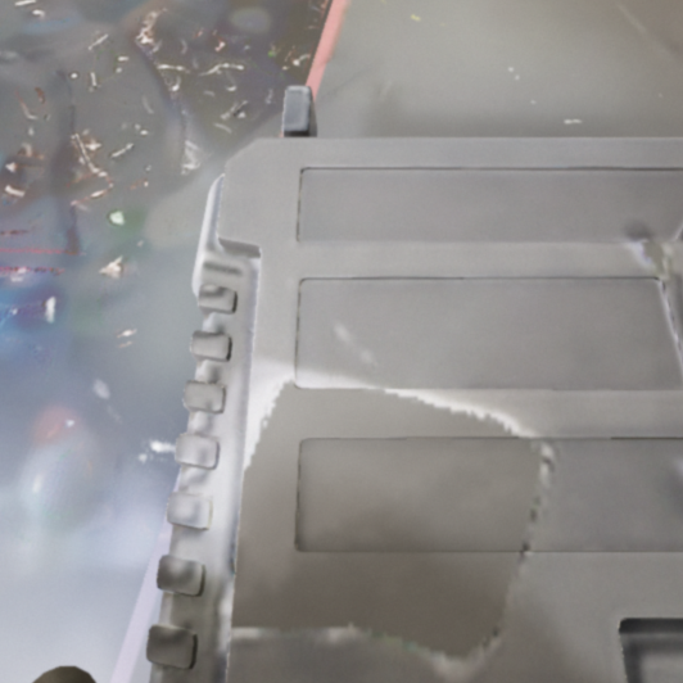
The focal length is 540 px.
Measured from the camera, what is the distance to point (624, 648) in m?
0.079

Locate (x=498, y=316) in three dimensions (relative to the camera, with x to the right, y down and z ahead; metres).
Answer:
(0.031, -0.005, 0.105)

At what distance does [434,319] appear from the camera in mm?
105

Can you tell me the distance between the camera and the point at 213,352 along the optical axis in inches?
4.16

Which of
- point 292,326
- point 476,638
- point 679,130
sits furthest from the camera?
point 679,130

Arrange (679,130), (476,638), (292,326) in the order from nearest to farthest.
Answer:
(476,638), (292,326), (679,130)

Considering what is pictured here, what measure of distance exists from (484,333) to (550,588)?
0.153ft

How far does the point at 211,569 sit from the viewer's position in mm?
89

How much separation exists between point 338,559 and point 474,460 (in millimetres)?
29

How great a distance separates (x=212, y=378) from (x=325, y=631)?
50mm

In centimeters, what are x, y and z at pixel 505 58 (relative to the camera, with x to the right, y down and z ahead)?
(6.4, -11.0, 21.5)

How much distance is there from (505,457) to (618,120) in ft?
0.551

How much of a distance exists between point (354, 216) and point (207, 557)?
7.3 centimetres

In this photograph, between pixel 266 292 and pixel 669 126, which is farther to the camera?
pixel 669 126

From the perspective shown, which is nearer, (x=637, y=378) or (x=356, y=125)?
(x=637, y=378)

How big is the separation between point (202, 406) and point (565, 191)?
0.290 ft

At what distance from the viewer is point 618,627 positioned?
0.078 metres

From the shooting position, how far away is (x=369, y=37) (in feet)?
0.728

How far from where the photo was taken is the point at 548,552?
8.4 centimetres

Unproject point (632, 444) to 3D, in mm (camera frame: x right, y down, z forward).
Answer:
(52, 19, 91)

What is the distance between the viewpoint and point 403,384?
100 millimetres

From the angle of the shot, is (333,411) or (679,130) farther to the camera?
(679,130)

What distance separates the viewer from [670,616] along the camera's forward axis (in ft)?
0.256
